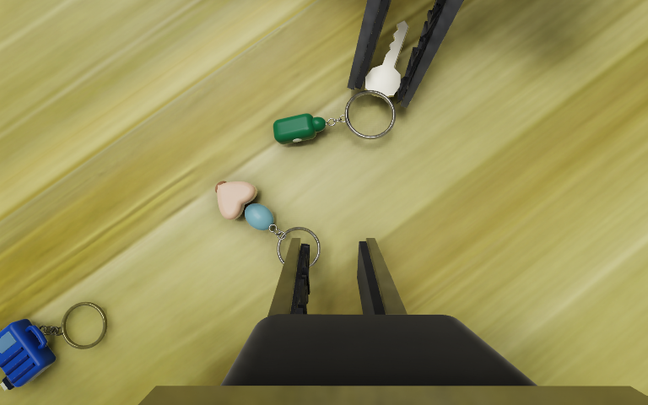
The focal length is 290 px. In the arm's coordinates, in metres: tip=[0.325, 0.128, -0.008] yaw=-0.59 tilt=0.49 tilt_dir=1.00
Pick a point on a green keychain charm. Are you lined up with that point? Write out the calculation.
Green keychain charm: pixel (288, 125)
Going straight down, the gripper lands at: (331, 252)
Offset right in the picture ~ -0.023 m
Offset up in the picture ~ 0.067 m
Picture right, in the arm's axes = (cos(yaw), sin(yaw)) = (cos(-0.59), sin(-0.59)) = (0.831, -0.556)
Picture up, in the arm's axes = (-sin(yaw), cos(yaw)) = (0.556, 0.831)
Move = offset right * picture right + offset up * picture up = -0.023 * (0.831, -0.556) + 0.067 * (0.556, 0.831) = (0.018, 0.068) m
New position = tip + move = (0.325, 0.128) + (0.018, 0.068) = (0.343, 0.196) m
Distance to move = sqrt(0.018**2 + 0.068**2) = 0.070 m
Lined up (within 0.02 m)? 0.070 >= 0.02, so no
